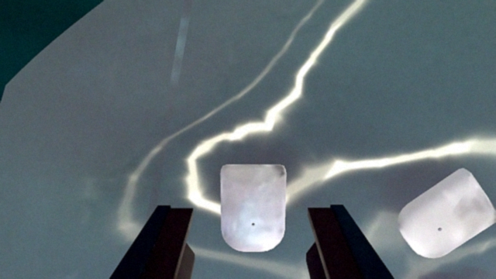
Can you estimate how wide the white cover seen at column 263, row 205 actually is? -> 22mm
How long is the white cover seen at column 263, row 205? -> 31mm
